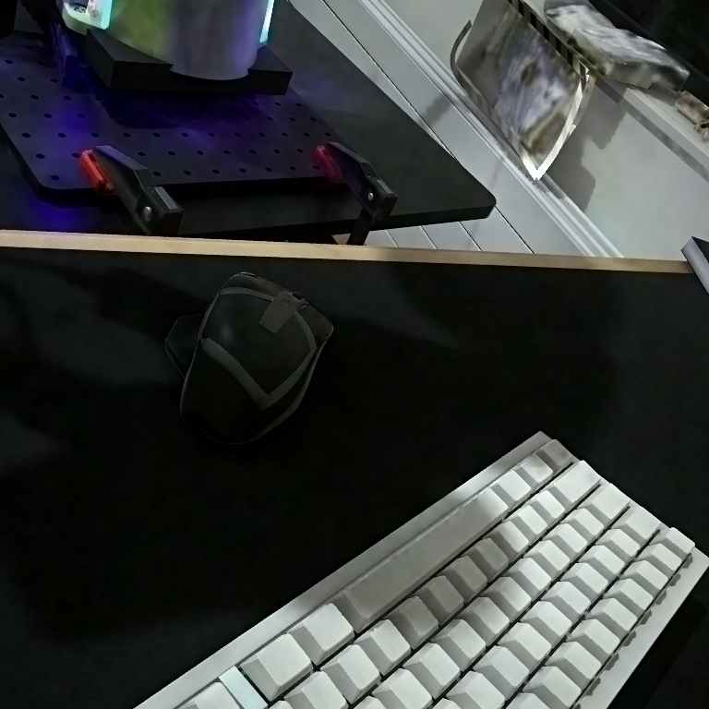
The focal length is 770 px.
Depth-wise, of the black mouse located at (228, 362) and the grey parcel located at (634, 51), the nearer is the black mouse.
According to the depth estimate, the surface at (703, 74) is 1292 mm from the camera.
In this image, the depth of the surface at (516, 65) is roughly 1220 mm.
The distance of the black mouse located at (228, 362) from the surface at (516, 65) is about 1011 mm.
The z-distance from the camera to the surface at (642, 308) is 673 mm.
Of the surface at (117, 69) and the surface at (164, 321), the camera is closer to the surface at (164, 321).
